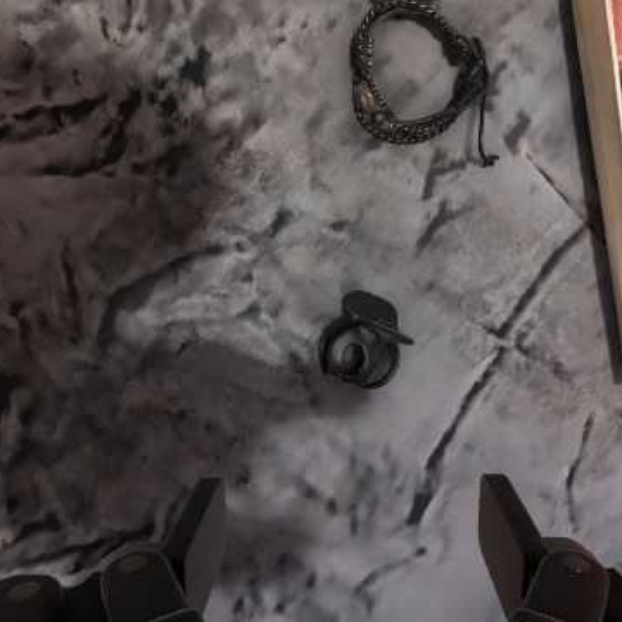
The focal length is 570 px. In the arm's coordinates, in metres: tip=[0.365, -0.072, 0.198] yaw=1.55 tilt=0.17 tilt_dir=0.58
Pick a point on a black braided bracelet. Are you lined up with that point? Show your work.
Black braided bracelet: at (479, 68)
Going straight down, the gripper lands at: (320, 299)
Gap right in the image ≈ 0.081 m
Gap up in the image ≈ 0.125 m
Image right, in the arm's axes = (cos(yaw), sin(yaw)) = (cos(1.55), sin(1.55)) = (0.021, 1.000)
Image up, in the arm's axes = (-sin(yaw), cos(yaw)) = (-1.000, 0.021)
Move = gap right × image right + gap up × image up = 0.081 × (0.021, 1.000) + 0.125 × (-1.000, 0.021) = (-0.123, 0.084) m
Target = tip + move = (0.365, -0.072) + (-0.123, 0.084) = (0.242, 0.012) m
Distance to move = √((-0.123)² + 0.084²) = 0.149 m
Lined up (within 0.02 m)? 0.149 ≥ 0.02, so no
